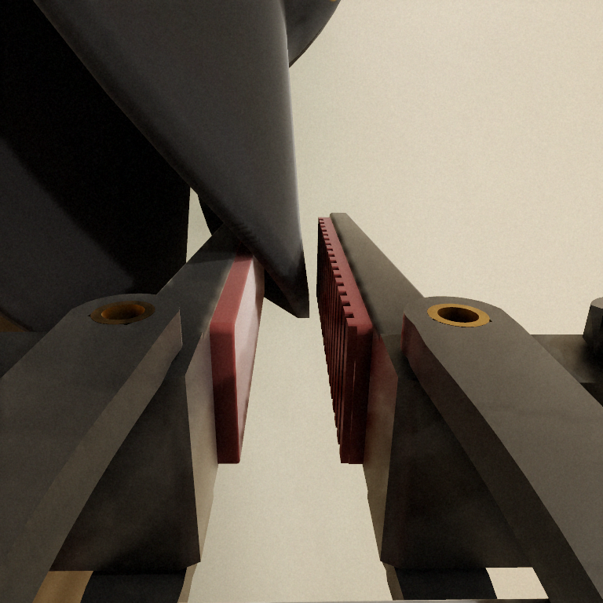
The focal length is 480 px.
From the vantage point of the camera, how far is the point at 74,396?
0.033 metres

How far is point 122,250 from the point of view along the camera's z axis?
0.096 meters

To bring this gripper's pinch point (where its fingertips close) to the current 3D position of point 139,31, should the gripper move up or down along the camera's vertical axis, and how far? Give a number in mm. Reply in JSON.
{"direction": "up", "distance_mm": 25}

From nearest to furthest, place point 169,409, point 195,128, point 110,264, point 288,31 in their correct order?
point 169,409 → point 195,128 → point 110,264 → point 288,31

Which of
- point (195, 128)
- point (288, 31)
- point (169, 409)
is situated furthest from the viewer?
point (288, 31)

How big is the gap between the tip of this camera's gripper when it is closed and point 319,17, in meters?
0.080

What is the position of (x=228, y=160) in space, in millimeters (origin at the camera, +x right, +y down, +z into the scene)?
(-12, -23, 77)

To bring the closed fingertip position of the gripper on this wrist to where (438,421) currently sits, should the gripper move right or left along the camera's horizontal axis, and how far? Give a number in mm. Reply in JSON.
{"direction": "right", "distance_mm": 16}

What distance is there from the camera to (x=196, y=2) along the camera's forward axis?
0.077m

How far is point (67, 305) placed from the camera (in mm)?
82

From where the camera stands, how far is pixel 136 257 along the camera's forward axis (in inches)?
3.96

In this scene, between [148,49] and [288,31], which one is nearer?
[148,49]

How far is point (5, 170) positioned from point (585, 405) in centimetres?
8.1

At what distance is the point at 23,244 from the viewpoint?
7.6cm

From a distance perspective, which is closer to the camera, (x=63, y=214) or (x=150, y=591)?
(x=150, y=591)

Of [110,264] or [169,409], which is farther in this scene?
[110,264]

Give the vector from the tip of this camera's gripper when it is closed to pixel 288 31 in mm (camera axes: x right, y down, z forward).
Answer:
(-1, -67, 16)

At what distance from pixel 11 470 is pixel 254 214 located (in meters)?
0.062

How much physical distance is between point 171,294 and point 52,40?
5.3 cm

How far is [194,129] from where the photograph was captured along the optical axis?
2.75 inches

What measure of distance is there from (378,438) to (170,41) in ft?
0.202

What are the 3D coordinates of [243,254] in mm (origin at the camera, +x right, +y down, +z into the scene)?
(-11, -9, 88)

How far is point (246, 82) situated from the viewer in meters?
0.088

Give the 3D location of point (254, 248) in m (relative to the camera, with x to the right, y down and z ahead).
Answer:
(-0.008, -0.009, 0.085)

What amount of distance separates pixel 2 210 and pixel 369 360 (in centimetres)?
5.9

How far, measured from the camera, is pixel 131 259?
9.9 centimetres
